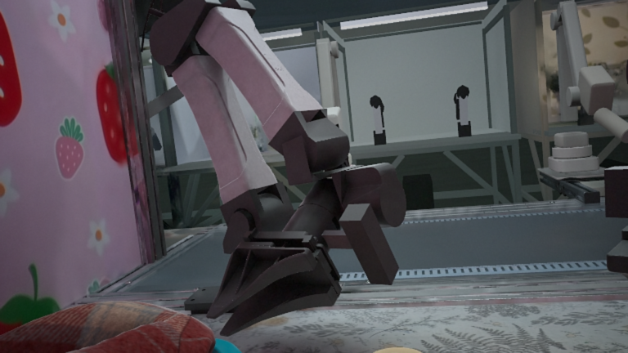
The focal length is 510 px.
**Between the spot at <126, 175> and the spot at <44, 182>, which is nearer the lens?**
the spot at <44, 182>

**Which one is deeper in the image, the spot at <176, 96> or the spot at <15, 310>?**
the spot at <176, 96>

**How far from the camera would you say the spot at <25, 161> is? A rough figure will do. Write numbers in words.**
seventy-one centimetres

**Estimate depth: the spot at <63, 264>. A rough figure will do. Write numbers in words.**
seventy-seven centimetres

